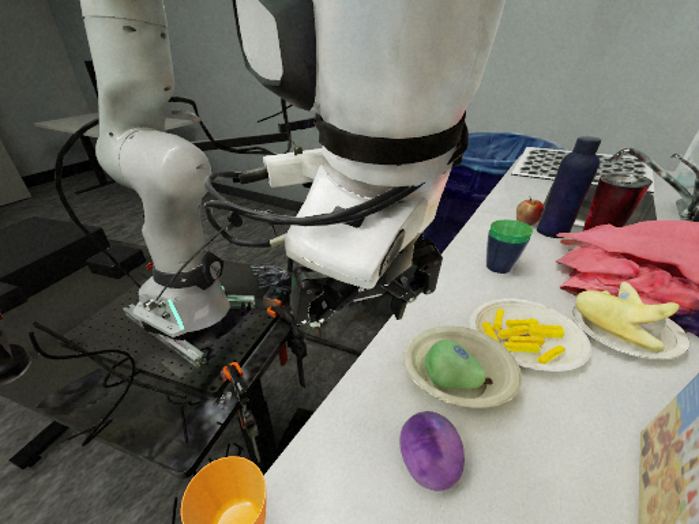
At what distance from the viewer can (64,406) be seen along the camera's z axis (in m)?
0.605

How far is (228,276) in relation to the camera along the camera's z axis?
3.328 ft

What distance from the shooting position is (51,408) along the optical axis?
1.963 feet

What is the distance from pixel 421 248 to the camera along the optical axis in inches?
13.69

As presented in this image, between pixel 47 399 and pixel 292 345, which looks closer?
pixel 47 399

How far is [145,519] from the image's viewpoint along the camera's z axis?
1033 millimetres

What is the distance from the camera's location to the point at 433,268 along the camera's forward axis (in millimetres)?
348

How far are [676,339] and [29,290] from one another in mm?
1473

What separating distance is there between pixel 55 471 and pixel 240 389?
4.035ft

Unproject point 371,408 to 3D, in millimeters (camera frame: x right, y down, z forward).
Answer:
(29, 211, 471)

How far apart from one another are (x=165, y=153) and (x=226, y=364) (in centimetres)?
41.4

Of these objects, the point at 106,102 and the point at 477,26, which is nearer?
the point at 477,26

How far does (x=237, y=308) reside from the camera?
2.797ft

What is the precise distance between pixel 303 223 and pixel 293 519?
1.097ft

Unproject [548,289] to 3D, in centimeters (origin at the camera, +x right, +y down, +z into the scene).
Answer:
(39.2, 6.4, 73.4)

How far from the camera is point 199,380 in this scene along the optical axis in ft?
2.130
